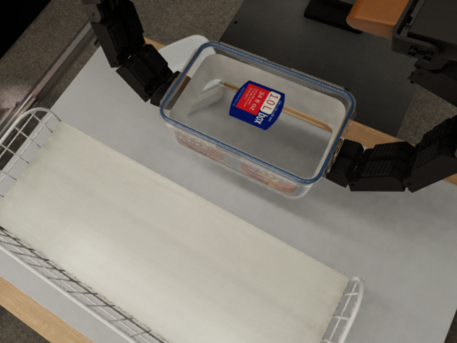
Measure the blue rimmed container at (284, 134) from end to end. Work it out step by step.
Actual size ≈ 19.4 cm
Endpoints: (172, 83), (340, 148)
Apparent size = √((340 − 172)² + (148 − 83)²) = 180 px
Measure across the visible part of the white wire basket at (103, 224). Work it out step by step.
Actual size ≈ 16.4 cm
Endpoints: (116, 332), (191, 192)
Apparent size = √((191 − 116)² + (332 − 192)²) = 159 px
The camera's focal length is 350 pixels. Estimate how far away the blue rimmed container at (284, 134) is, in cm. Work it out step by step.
Distance from the camera = focal length × actual size / apparent size = 350 × 19.4 / 180 = 37.7 cm
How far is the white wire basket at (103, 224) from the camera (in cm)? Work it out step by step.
Distance from the camera = focal length × actual size / apparent size = 350 × 16.4 / 159 = 36.1 cm
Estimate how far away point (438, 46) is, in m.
0.183
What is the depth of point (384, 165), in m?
0.335
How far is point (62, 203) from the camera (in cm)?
40.9
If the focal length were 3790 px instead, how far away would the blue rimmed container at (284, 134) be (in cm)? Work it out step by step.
Distance from the camera = focal length × actual size / apparent size = 3790 × 19.4 / 180 = 408.5 cm
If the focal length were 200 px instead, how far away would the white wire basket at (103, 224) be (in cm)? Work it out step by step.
Distance from the camera = focal length × actual size / apparent size = 200 × 16.4 / 159 = 20.6 cm
